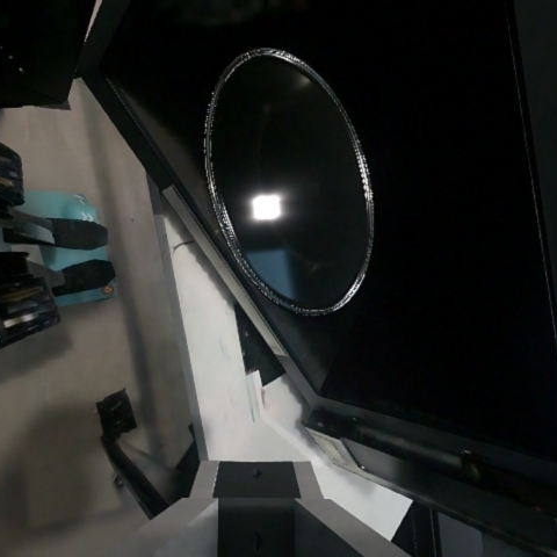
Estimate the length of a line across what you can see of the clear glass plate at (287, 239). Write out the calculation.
Actual span: about 36.1 cm
Edge pixels: (256, 50), (322, 314)
Apparent span = sqrt((322 - 256)^2 + (314 - 50)^2) = 272 px
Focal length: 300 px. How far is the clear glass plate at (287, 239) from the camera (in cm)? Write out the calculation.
Distance from the camera = focal length * actual span / apparent span = 300 * 36.1 / 272 = 39.8 cm
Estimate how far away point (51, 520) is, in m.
0.867
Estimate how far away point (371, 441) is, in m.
0.371
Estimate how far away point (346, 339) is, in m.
0.467
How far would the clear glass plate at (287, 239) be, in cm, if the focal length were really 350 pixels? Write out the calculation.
Distance from the camera = focal length * actual span / apparent span = 350 * 36.1 / 272 = 46.5 cm
